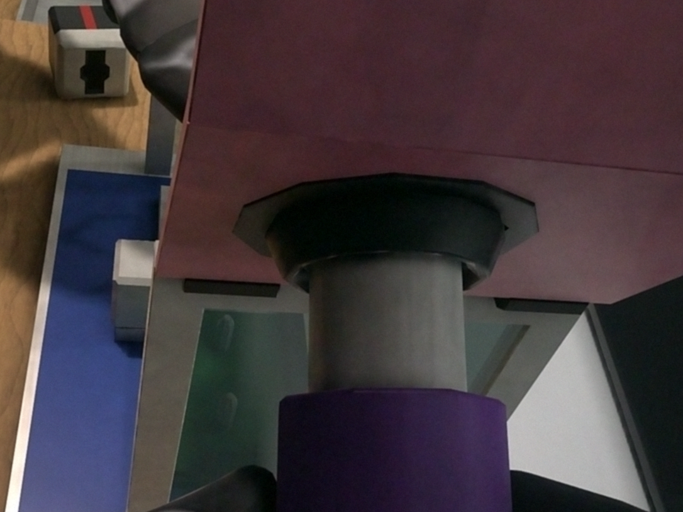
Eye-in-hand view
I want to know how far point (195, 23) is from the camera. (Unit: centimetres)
~16 cm
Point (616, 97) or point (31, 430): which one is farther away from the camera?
Point (31, 430)
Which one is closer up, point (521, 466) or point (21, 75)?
Point (521, 466)
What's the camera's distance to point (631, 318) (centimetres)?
~40 cm
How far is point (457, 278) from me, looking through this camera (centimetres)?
~13 cm
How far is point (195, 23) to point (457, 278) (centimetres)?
~7 cm
